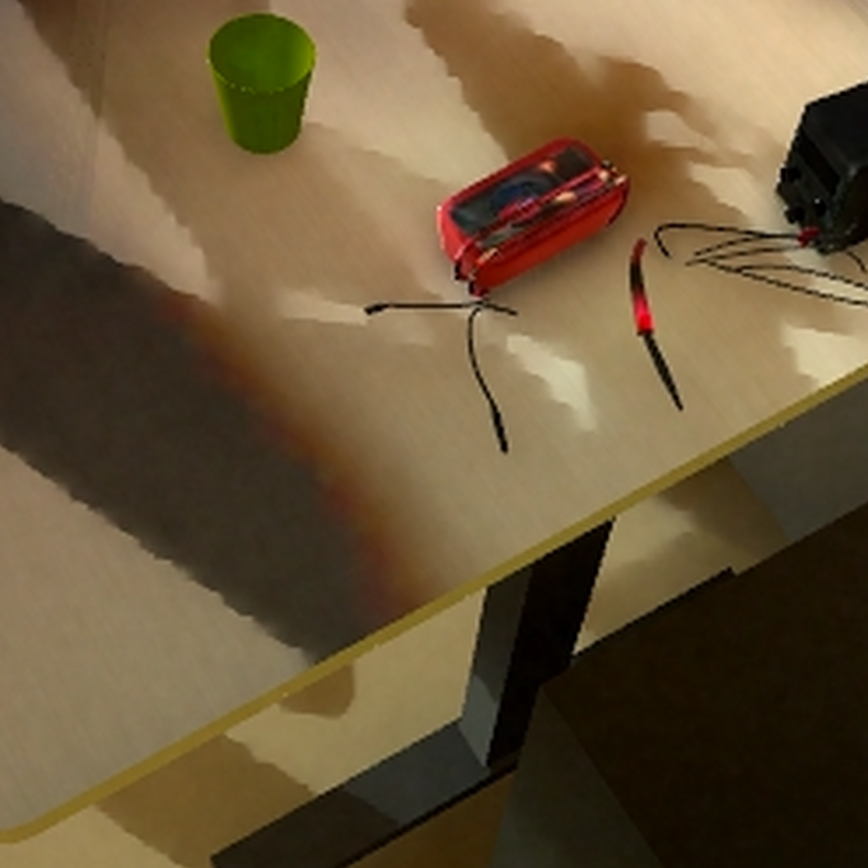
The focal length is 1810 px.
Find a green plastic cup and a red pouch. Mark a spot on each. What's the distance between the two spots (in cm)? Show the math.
Green plastic cup: pixel (271, 96), depth ≈ 128.1 cm
Red pouch: pixel (505, 211), depth ≈ 128.4 cm
Difference in the image plane ≈ 18.5 cm
Depth difference = 128.4 - 128.1 = 0.3 cm
Distance = √(difference in the image plane² + depth difference²) = √(18.5² + 0.3²) = 18.5 cm
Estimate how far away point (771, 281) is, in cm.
131.7
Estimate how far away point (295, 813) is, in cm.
180.0
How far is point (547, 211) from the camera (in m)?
1.296
